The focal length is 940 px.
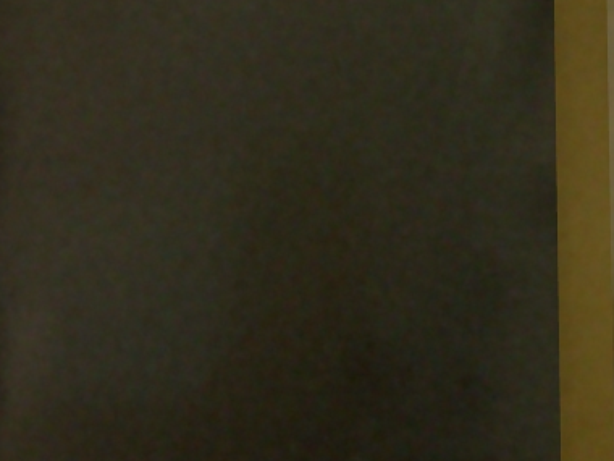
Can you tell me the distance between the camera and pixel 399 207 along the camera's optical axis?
88mm

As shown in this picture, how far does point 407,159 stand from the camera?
0.089 m

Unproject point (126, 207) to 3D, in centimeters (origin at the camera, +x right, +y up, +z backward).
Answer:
(-1.7, 0.2, -8.8)

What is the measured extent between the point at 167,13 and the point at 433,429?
0.047 metres

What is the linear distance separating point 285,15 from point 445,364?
36 millimetres

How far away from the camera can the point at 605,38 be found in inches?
3.54

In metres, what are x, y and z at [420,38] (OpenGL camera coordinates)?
(0.011, 0.018, -0.089)

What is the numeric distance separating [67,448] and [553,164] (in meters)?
0.053

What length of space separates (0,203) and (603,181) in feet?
0.188

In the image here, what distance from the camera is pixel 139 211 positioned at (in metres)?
0.088

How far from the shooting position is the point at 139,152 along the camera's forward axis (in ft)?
0.290

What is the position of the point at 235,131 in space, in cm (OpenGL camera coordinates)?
(-0.7, 0.9, -8.9)

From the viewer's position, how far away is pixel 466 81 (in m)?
0.089

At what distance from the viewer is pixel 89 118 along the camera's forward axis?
88 millimetres

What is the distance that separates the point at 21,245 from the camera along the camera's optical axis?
0.088 meters

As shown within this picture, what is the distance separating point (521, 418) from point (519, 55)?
3.4 cm

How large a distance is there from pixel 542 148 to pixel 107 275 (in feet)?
0.140

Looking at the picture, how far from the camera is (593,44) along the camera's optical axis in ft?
0.295
